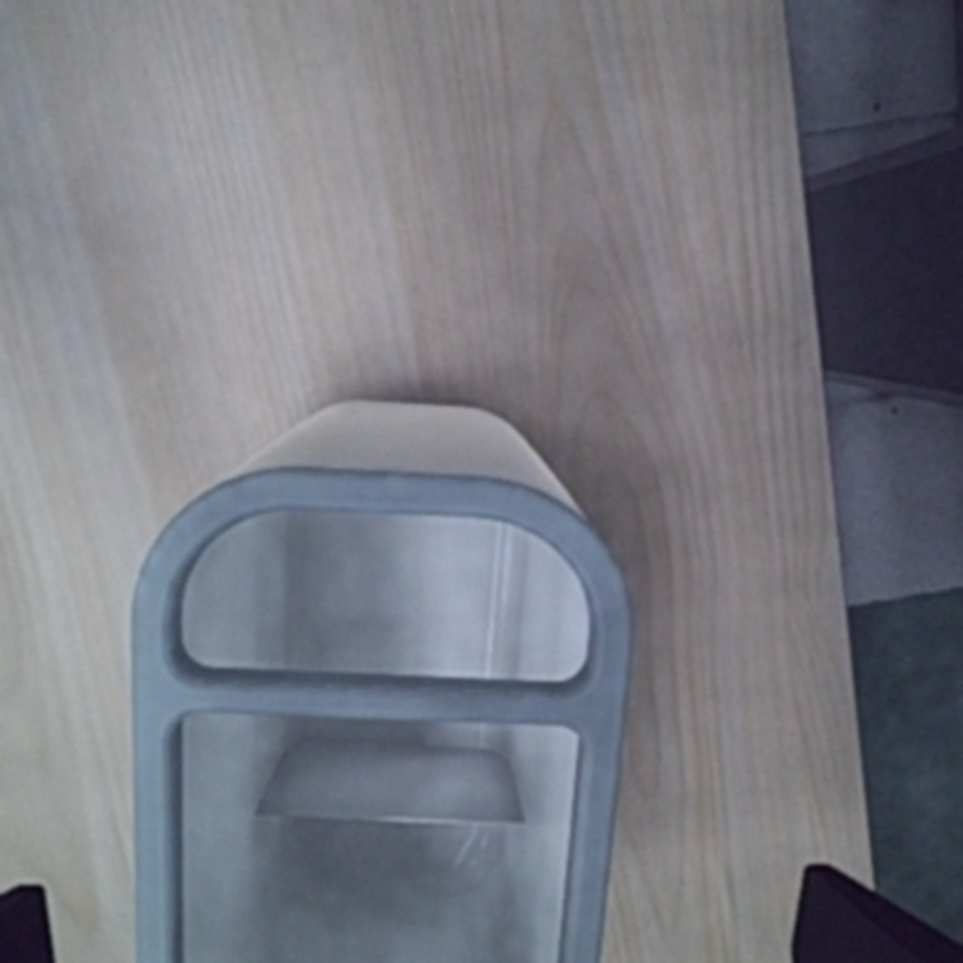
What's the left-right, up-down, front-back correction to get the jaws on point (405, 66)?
Left by 0.9 cm, up by 11.6 cm and forward by 16.2 cm
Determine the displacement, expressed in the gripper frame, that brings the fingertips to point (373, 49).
Left by 1.7 cm, up by 12.0 cm and forward by 16.2 cm
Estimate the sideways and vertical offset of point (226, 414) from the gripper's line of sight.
Left by 5.9 cm and up by 2.7 cm
